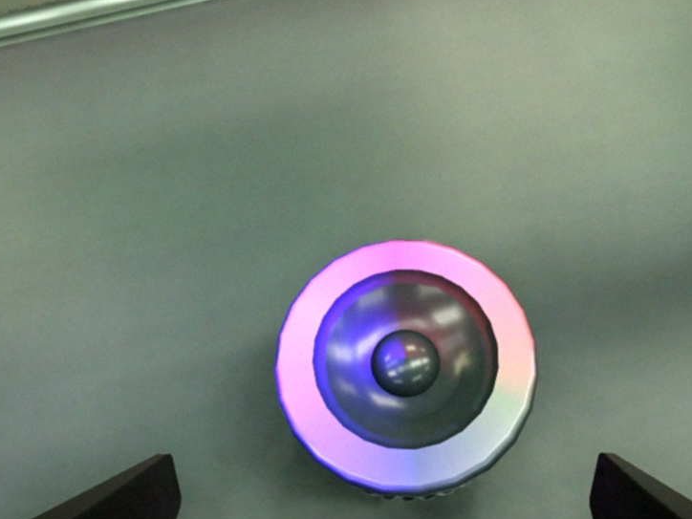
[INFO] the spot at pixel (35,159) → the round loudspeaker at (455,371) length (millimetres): 206
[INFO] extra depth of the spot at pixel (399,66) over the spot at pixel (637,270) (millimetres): 56
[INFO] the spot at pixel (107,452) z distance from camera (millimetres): 169
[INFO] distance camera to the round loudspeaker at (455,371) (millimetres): 109
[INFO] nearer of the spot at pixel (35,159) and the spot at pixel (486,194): spot at pixel (486,194)
